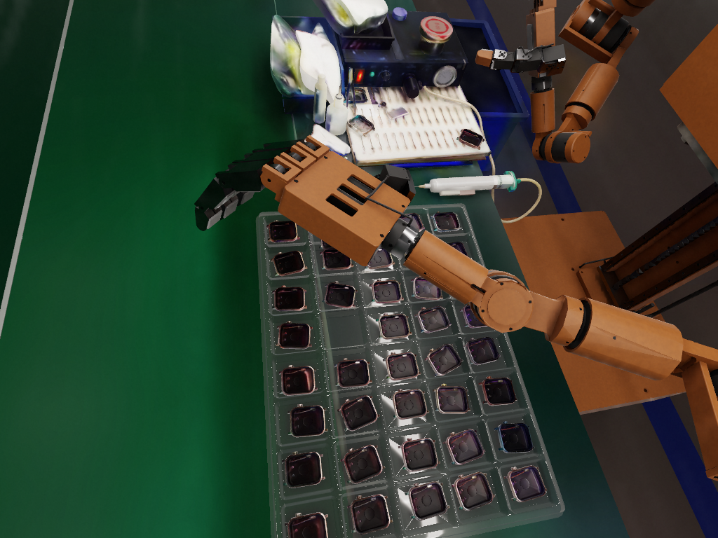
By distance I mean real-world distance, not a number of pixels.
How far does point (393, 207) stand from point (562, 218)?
101.1 centimetres

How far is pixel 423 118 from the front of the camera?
32.91 inches

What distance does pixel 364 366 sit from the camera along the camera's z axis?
58.8cm

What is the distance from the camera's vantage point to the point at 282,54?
75.8cm

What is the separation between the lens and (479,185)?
2.503ft

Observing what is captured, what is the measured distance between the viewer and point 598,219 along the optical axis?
1.331 meters

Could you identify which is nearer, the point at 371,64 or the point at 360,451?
the point at 360,451

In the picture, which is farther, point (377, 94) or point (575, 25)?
point (575, 25)

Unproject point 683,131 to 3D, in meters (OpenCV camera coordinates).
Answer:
(0.522, -0.221, 0.667)

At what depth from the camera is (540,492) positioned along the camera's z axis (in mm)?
539

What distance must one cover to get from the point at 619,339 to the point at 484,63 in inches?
25.06

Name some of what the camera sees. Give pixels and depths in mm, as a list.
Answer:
- watch case [404, 410]: 567 mm

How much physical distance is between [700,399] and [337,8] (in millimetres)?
832

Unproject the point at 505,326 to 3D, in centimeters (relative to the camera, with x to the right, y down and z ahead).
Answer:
(17.3, 6.7, 48.7)

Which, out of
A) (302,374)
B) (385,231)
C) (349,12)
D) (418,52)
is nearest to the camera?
(385,231)

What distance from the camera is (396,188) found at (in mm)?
550

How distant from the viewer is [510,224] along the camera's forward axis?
50.03 inches

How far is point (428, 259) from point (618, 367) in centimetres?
27.2
